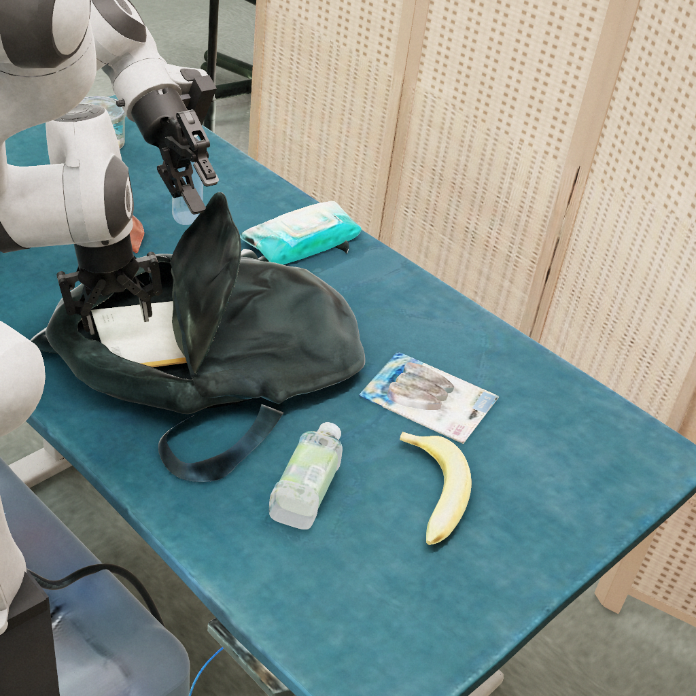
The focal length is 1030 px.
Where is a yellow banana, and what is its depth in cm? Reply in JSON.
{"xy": [460, 489], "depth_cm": 132.5}
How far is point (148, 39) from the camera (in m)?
1.492
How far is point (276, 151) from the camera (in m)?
2.658
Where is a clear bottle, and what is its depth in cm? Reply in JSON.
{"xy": [322, 464], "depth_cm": 130.5}
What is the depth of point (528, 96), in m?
2.057
